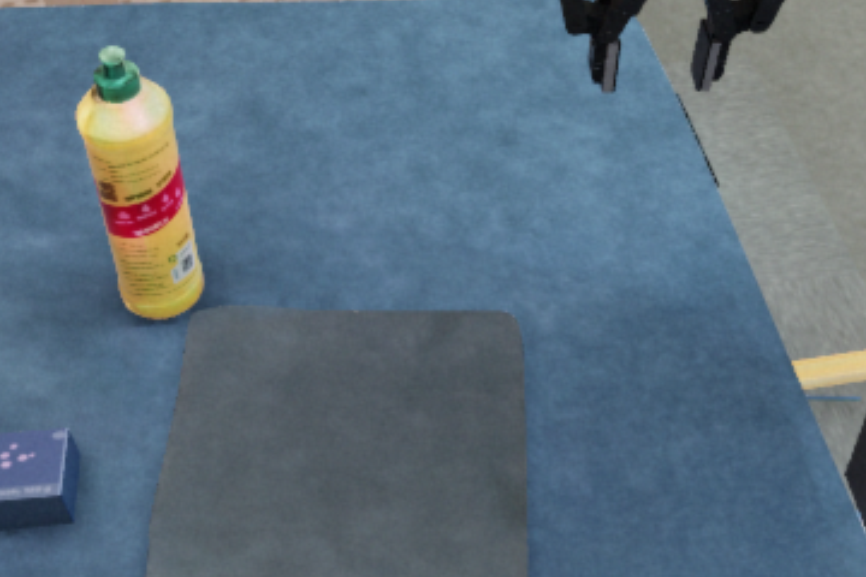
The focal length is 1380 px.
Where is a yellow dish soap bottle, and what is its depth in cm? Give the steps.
Pixel: (126, 174)
Edge pixels: (101, 208), (185, 191)
Apparent size = sqrt((185 - 101)^2 + (208 - 191)^2) = 86 px
True size ≈ 5.6 cm
Depth = focal length * true size / apparent size = 1380 * 5.6 / 86 = 89.9 cm
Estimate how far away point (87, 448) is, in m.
0.94
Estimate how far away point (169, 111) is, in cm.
90.8
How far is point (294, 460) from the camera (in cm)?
93.4
